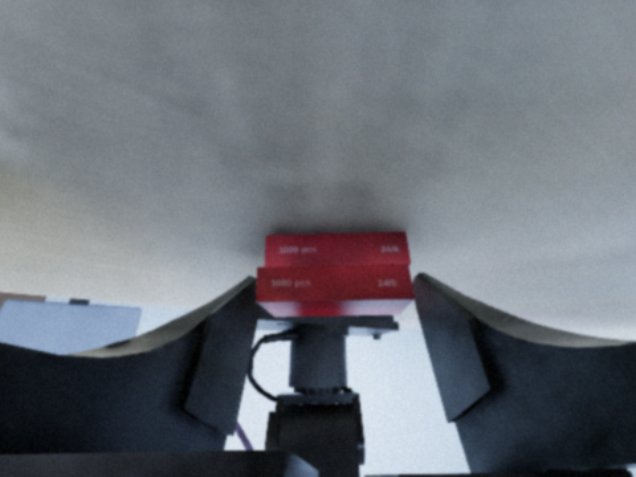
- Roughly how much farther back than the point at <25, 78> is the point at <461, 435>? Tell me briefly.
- It's 3.6 cm farther away.
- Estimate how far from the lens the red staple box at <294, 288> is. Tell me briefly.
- It's roughly 12.9 cm from the lens.
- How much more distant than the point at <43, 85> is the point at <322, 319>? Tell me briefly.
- Depth difference is 22.4 cm.
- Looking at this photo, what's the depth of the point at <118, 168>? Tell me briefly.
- The depth is 9.8 cm.
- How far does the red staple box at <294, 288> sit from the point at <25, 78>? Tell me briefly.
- Close to 10.2 cm.
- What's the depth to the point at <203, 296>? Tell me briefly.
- Around 25.7 cm.
